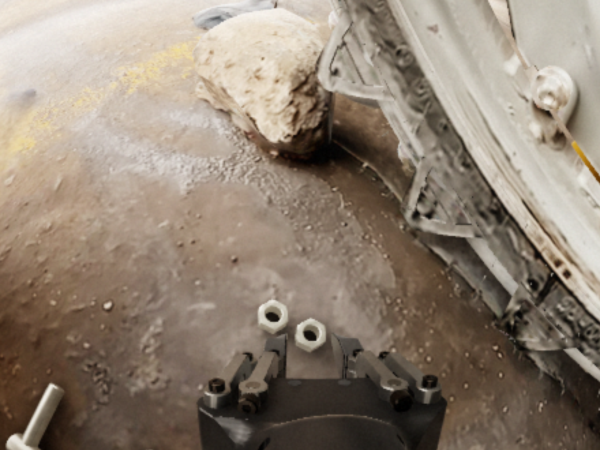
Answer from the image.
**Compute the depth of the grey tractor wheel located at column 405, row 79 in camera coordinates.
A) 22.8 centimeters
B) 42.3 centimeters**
A

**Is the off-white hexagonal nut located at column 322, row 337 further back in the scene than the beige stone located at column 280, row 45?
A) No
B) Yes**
A

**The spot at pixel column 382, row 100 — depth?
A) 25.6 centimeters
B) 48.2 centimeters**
A

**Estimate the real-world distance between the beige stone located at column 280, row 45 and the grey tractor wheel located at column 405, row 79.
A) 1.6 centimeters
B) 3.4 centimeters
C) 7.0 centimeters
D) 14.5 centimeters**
D

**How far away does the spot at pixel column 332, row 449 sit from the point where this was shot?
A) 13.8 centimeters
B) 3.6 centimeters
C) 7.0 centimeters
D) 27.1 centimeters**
C

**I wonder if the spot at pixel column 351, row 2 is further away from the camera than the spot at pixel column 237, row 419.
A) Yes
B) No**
A

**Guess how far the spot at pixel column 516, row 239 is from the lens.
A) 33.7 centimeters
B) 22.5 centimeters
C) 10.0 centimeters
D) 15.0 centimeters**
B

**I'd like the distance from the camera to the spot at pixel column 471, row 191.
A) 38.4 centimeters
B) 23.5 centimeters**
B

